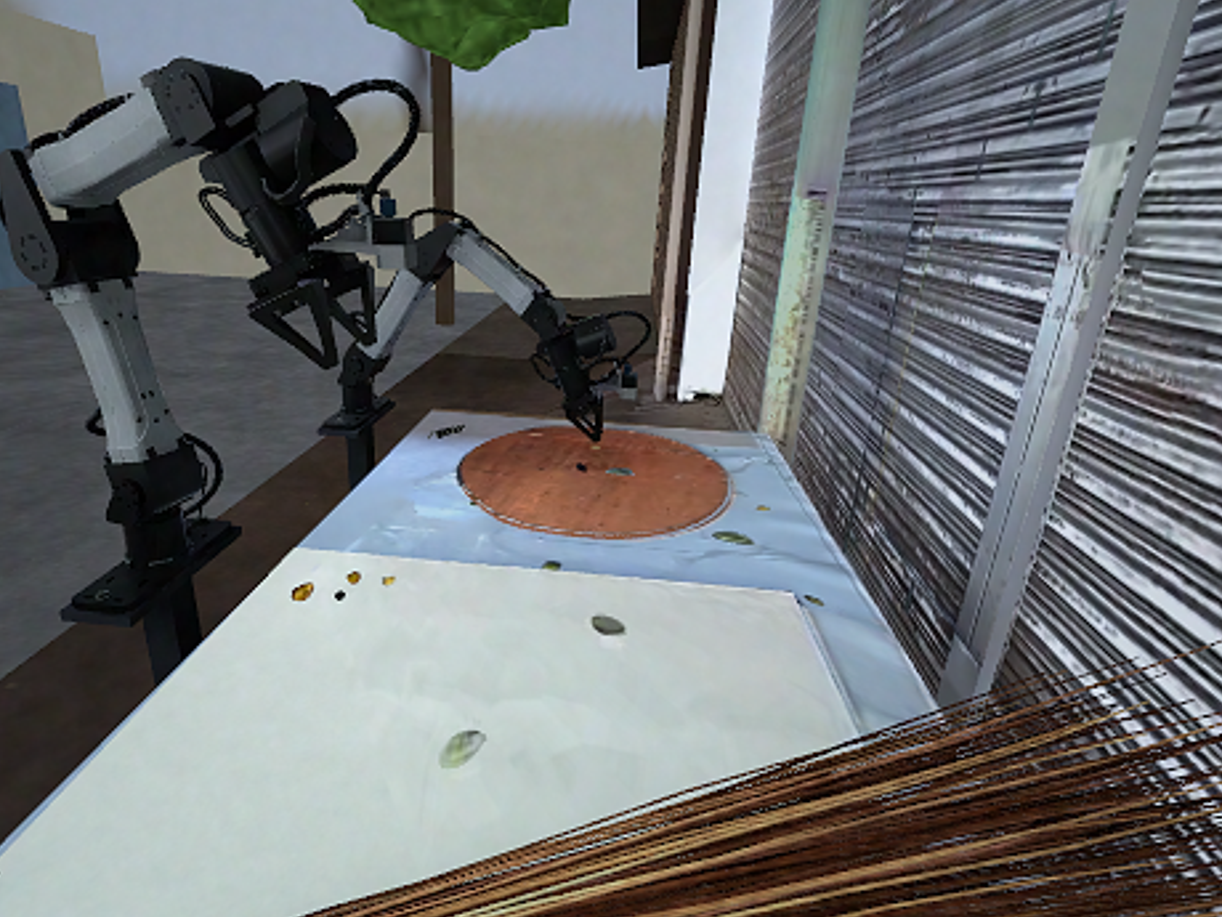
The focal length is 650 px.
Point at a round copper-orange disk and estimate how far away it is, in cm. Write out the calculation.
Location: (644, 501)
Opposite edges: (459, 474), (727, 492)
Apparent size = √((727 − 459)² + (492 − 474)²) = 269 px
True size ≈ 46.1 cm
Depth = focal length × true size / apparent size = 650 × 46.1 / 269 = 111.4 cm
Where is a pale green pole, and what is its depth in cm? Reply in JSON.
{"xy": [830, 62], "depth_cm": 121.5}
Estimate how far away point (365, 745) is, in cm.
56.3
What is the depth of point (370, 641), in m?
0.693
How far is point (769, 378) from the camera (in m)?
1.435
